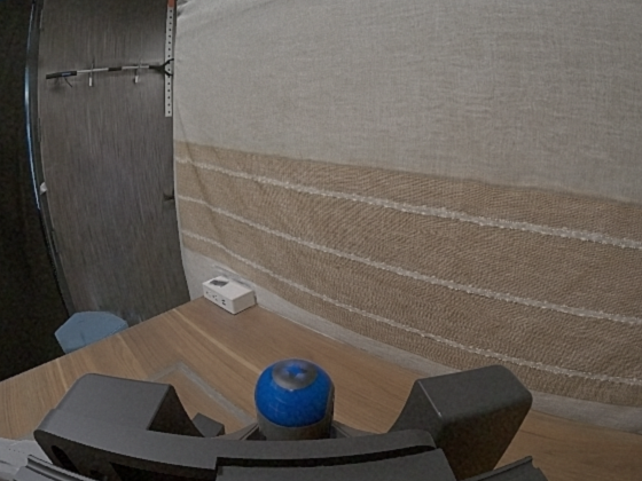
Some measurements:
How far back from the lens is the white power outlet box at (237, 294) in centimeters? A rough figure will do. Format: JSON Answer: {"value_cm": 76}
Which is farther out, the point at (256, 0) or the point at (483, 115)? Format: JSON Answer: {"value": "point at (256, 0)"}
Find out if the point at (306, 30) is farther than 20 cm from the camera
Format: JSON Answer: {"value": true}
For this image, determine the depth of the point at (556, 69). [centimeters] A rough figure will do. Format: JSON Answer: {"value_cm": 28}
